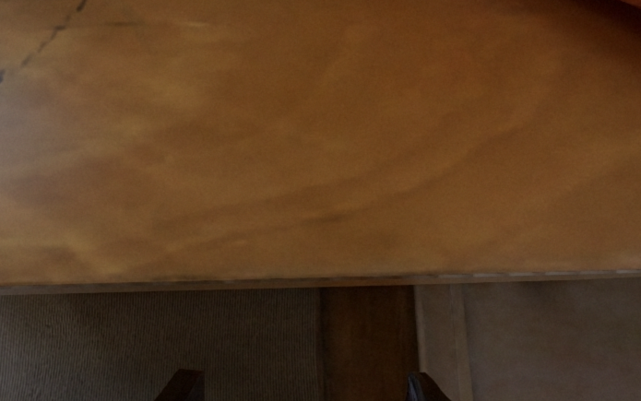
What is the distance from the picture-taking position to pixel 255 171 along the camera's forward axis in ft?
0.276

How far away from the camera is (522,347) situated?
505mm

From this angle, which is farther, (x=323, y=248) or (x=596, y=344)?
(x=596, y=344)

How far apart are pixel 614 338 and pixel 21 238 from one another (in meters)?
0.485

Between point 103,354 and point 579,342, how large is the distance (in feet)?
2.853

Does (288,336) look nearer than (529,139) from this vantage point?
No

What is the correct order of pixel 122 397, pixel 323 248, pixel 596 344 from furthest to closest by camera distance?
1. pixel 122 397
2. pixel 596 344
3. pixel 323 248

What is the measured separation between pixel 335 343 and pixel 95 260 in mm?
790

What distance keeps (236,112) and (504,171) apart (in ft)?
0.218

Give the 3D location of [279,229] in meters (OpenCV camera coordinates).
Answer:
(-0.010, 0.007, 0.081)

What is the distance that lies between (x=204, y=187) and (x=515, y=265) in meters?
0.074

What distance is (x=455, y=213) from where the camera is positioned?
8.6 centimetres

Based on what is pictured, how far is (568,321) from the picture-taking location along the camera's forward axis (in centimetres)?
42.9

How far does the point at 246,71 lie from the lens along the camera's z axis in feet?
0.297

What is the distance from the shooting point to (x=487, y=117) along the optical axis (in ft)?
0.305

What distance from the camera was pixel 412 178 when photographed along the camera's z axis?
8.7 cm

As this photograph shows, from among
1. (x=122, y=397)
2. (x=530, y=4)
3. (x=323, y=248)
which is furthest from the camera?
(x=122, y=397)

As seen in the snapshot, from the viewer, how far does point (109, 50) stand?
0.291 feet

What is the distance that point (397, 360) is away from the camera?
2.613ft

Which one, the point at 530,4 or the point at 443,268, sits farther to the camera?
the point at 530,4

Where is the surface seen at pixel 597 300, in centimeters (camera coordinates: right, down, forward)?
(28.8, 10.9, 39.4)

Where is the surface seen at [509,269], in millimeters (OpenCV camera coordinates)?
(42, 16, 84)

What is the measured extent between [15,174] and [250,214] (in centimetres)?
5.8
